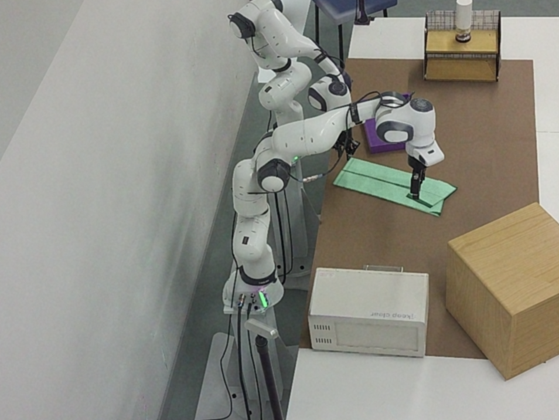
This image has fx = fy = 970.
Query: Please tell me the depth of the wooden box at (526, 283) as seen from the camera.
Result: roughly 2.88m
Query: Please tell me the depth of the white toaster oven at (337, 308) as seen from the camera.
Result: roughly 3.07m
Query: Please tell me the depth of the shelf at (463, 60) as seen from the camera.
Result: roughly 4.20m
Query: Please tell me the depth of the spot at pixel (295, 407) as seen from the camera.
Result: roughly 3.05m
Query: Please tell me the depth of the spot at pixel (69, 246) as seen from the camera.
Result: roughly 2.95m
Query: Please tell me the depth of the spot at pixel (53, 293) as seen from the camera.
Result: roughly 2.84m
